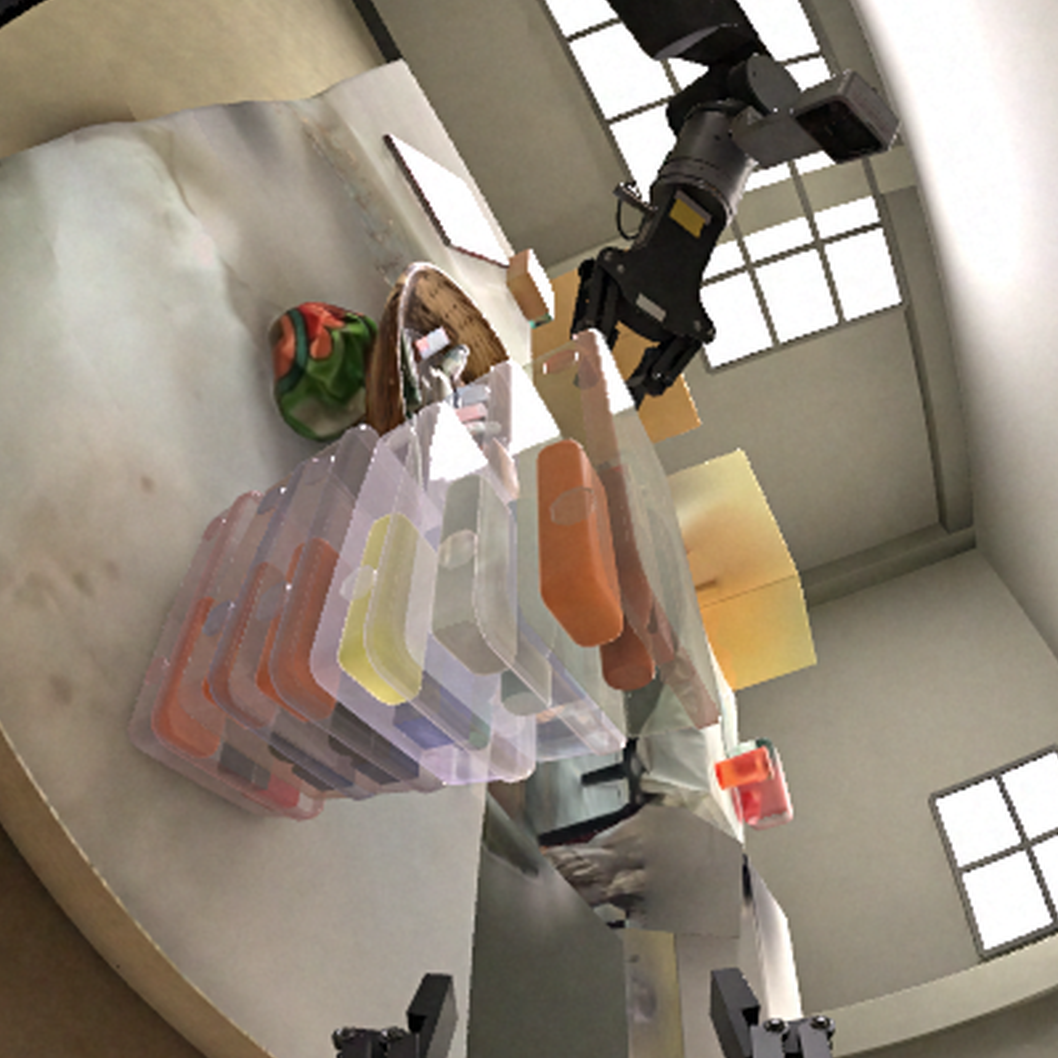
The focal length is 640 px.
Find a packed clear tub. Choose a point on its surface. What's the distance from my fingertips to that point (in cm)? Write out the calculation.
Where the fingertips would meet: at (583, 1004), depth ≈ 13.5 cm
Packed clear tub: at (597, 587), depth ≈ 18.4 cm
Ahead = object depth - fingertip depth = 18.4 - 13.5 = 4.9 cm
Right of the fingertips ≈ 0.5 cm
Down from the fingertips ≈ -10.4 cm
Total distance = √(ahead² + right² + down²) = √(4.9² + 0.5² + (-10.4)²) = 11.5 cm
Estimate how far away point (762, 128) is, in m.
0.308
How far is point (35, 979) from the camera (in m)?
0.145
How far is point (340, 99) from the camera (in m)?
0.676
